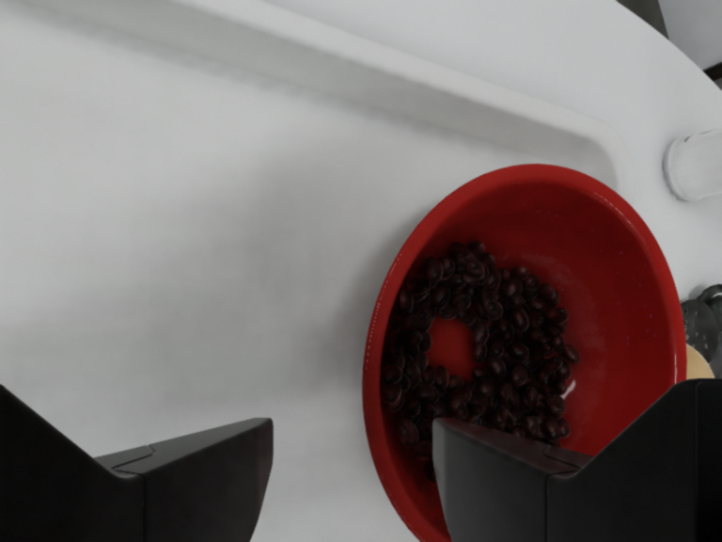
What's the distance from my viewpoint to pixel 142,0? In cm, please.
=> 15.8
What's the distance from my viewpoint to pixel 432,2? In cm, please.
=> 23.4
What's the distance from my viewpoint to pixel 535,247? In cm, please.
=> 22.4
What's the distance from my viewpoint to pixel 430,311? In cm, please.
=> 21.0
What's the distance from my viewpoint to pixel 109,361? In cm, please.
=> 16.9
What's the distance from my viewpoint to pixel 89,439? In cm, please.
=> 16.5
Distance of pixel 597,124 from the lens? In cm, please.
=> 23.1
